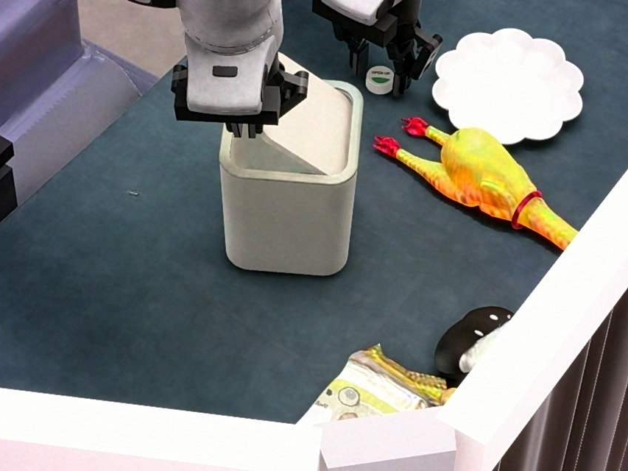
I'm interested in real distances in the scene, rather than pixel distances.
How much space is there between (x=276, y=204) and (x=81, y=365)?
0.255 meters

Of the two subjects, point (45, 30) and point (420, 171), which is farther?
point (45, 30)

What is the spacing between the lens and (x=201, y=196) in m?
2.141

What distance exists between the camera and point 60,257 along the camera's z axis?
2085 mm

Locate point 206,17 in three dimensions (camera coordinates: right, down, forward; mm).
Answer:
(-90, -182, 1663)

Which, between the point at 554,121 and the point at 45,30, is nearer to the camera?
the point at 554,121

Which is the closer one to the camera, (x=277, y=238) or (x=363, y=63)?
(x=277, y=238)

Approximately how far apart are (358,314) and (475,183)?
192 mm

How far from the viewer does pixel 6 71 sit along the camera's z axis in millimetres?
2315

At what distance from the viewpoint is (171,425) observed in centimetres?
74.6

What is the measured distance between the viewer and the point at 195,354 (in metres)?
2.014

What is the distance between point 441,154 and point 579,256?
1.335m

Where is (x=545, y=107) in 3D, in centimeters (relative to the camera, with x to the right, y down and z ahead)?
(25.9, -14.4, 222.9)

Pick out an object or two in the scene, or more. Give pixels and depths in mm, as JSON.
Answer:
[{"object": "white flower-shaped plate", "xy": [542, 93], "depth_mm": 2242}, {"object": "yellow rubber chicken", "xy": [482, 182], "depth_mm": 2096}]

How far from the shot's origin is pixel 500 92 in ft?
7.353

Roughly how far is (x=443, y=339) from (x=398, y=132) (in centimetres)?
31.6

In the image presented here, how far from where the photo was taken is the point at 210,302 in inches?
80.87

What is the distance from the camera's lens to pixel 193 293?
81.14 inches
